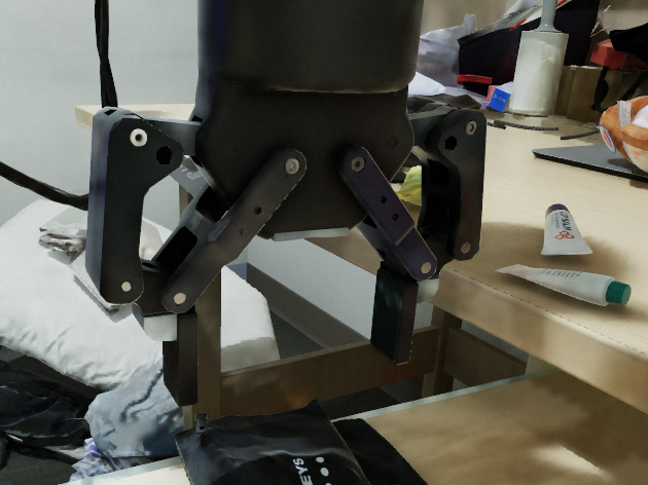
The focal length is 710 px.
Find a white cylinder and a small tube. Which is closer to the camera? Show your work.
White cylinder: pixel (535, 79), depth ≈ 100.5 cm
Small tube: pixel (555, 240), depth ≈ 43.6 cm
Compare the depths: 43.6 < 100.5
Closer: small tube
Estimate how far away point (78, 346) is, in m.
1.477
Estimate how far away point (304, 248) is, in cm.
211.9
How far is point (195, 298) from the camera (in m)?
0.242
